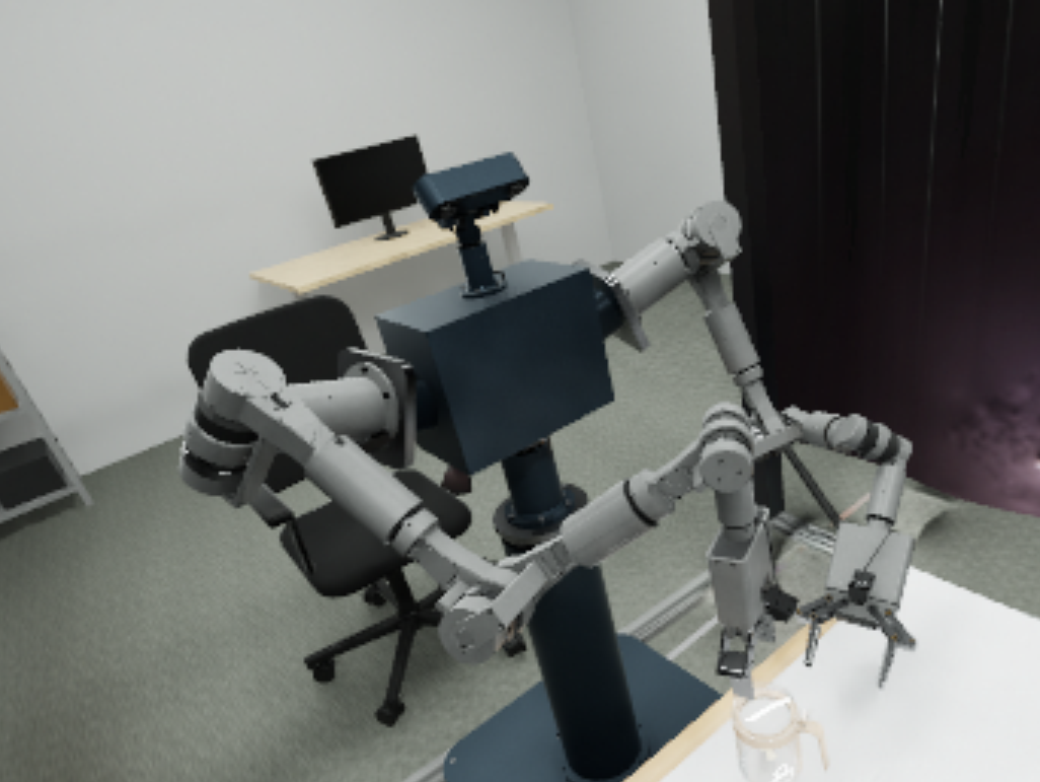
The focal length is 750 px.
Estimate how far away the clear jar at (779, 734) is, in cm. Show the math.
Real span ≈ 10.2 cm
Edges: (736, 741), (823, 727)
Apparent span = √((823 − 736)² + (741 − 727)²) = 88 px
Depth = focal length × real span / apparent span = 750 × 10.2 / 88 = 86.9 cm
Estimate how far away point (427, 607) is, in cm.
226.1
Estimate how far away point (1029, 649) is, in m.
1.028
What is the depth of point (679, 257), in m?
1.186
